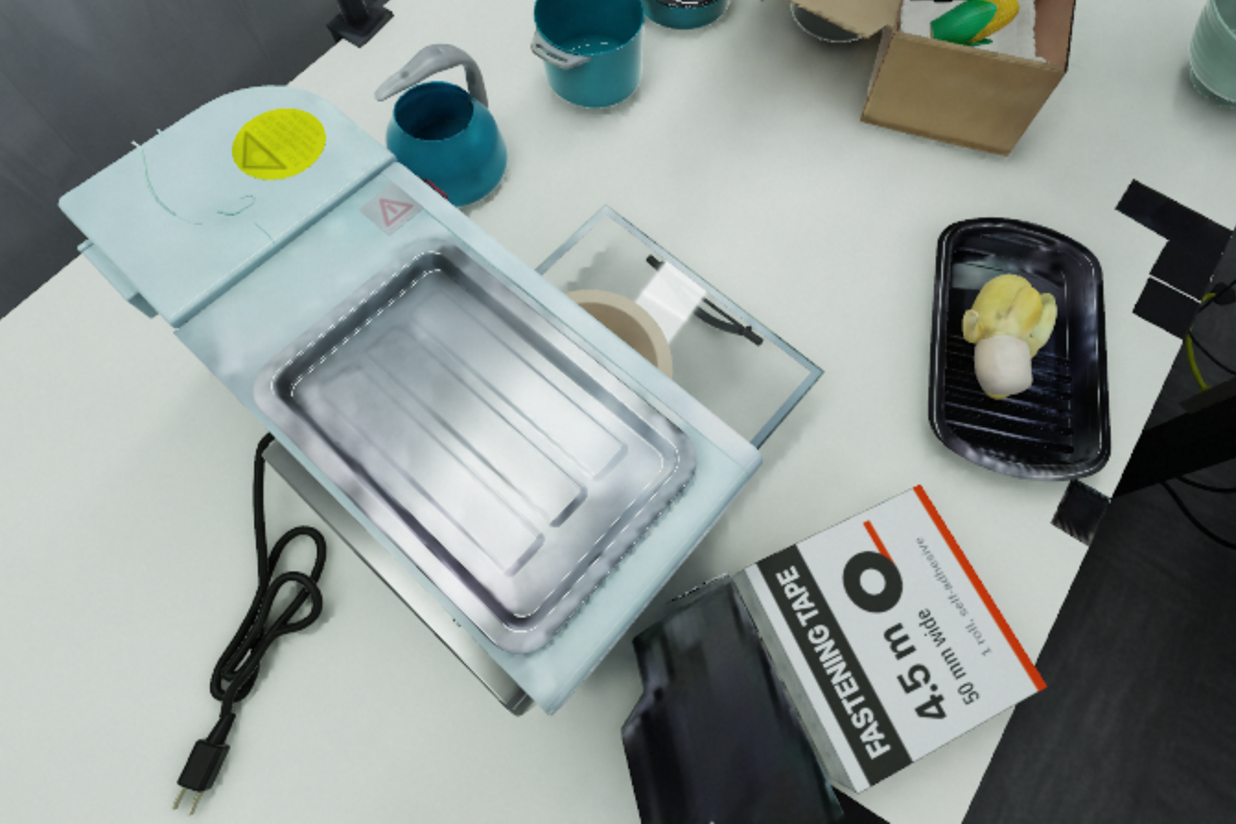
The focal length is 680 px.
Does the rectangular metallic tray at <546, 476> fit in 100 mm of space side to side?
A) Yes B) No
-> B) No
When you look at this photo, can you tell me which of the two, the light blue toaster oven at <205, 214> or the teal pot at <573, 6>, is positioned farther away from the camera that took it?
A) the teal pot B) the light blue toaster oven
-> A) the teal pot
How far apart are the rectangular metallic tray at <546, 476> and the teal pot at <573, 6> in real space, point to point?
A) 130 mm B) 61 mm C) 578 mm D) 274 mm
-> C) 578 mm
